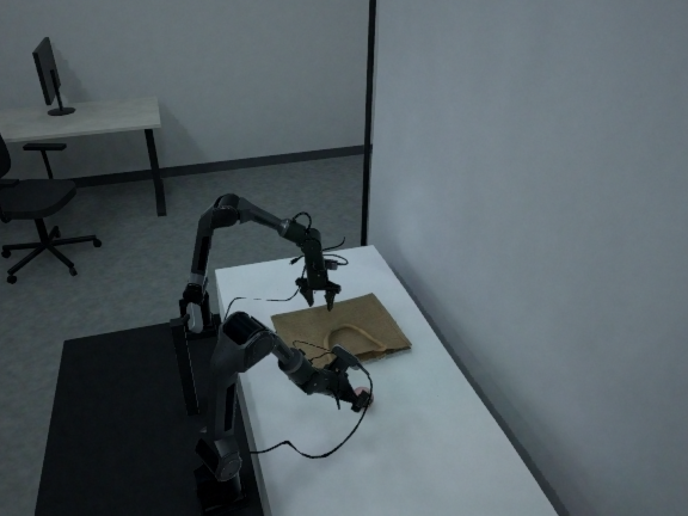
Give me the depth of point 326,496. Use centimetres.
130 centimetres, roughly.
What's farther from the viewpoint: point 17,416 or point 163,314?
Point 163,314 lies farther out.
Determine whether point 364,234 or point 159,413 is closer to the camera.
Looks like point 159,413.
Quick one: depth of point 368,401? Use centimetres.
Roughly 133 centimetres from the viewpoint.
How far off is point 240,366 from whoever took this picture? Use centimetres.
102 centimetres from the camera.
